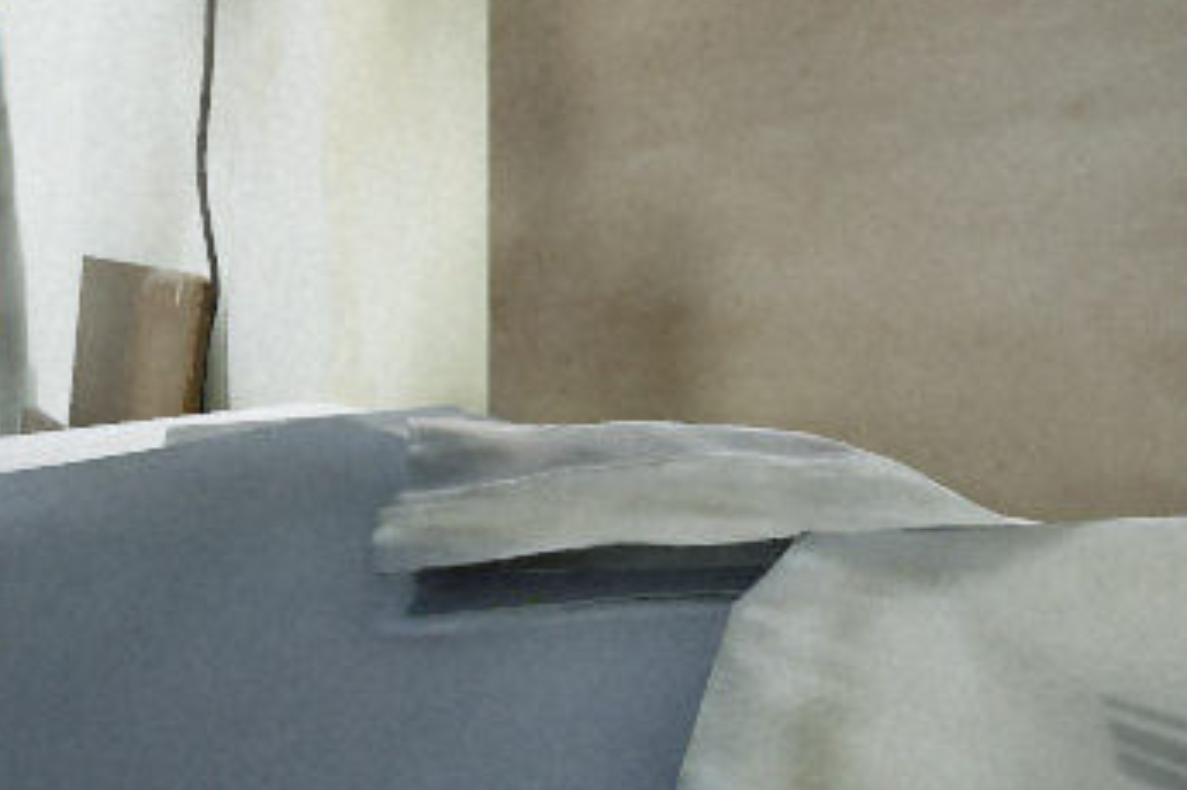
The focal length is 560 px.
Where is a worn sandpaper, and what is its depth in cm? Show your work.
Pixel: (536, 495)
Endpoints: (393, 496), (944, 486)
Apparent span = √((944 − 393)² + (496 − 486)²) = 551 px
Actual span ≈ 11.4 cm
Distance from the camera = focal length × actual span ÷ apparent span = 560 × 11.4 ÷ 551 = 11.6 cm
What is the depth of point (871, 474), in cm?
12.0
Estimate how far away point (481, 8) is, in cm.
26.8
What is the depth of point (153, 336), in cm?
54.9
